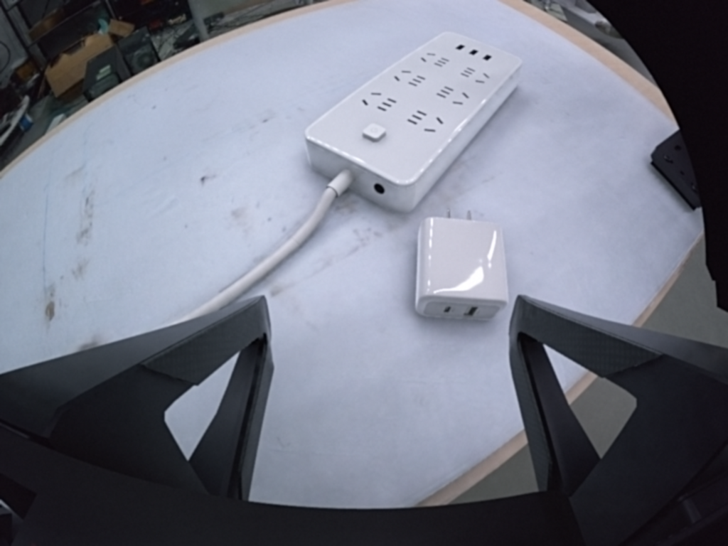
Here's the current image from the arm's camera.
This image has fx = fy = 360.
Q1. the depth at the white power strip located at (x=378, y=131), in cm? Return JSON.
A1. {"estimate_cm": 21.6}

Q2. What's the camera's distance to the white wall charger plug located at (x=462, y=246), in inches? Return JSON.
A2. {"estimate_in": 7.2}

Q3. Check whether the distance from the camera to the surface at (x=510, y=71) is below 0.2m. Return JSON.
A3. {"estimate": false}

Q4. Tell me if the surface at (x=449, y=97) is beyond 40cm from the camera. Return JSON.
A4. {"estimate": false}

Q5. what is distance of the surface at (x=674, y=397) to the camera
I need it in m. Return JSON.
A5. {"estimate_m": 0.038}

